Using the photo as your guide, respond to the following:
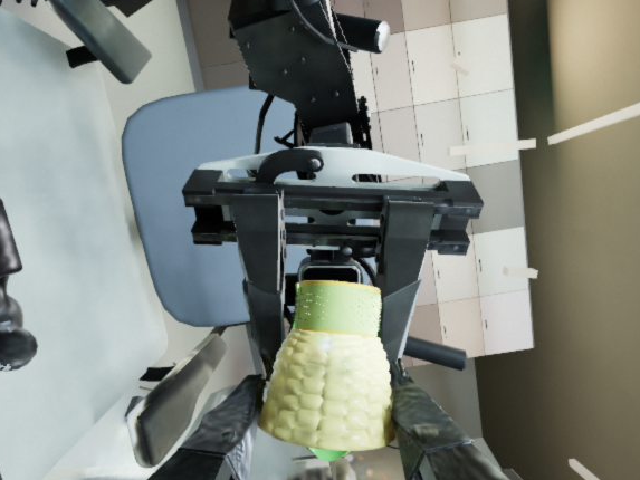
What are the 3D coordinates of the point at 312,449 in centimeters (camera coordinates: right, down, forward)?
(-0.3, 7.1, 12.8)

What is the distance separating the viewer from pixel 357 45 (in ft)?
1.05

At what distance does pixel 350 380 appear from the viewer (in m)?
0.10

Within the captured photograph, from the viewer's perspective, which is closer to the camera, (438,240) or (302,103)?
(438,240)

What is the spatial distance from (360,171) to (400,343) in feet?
0.34

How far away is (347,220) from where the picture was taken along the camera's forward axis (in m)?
0.22

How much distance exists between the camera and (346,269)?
26.8 centimetres

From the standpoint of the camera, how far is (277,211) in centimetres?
15.9

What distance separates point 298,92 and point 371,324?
20.3cm

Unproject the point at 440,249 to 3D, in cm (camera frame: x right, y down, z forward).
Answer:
(6.6, 0.5, 20.6)

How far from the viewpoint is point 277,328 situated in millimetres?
130

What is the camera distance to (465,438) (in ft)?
0.28

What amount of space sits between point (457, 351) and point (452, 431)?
36.7 centimetres

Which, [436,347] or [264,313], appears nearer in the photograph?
[264,313]

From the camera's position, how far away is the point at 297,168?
0.635ft

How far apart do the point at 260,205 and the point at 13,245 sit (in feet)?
0.60

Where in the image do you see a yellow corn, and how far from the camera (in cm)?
(323, 382), 9.4 cm
